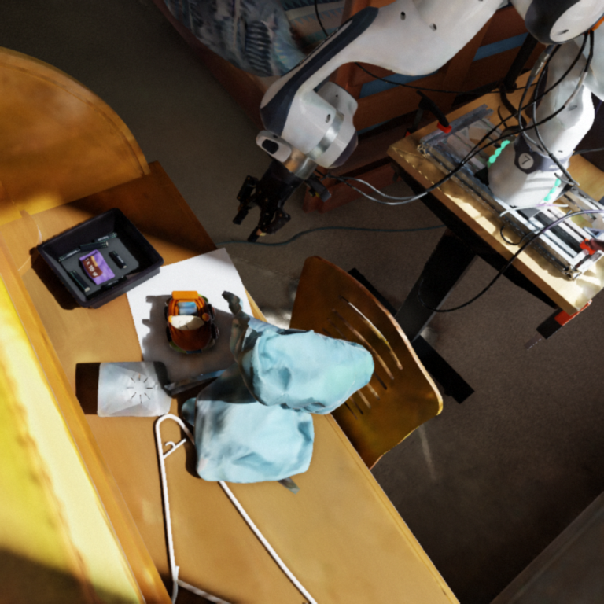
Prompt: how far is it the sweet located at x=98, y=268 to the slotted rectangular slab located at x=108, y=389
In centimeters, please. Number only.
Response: 26.6

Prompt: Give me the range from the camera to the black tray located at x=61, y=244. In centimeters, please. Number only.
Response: 90.7

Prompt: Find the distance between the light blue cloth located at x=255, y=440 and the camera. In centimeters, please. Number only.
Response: 75.1

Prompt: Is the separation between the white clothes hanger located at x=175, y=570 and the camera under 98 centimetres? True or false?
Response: true

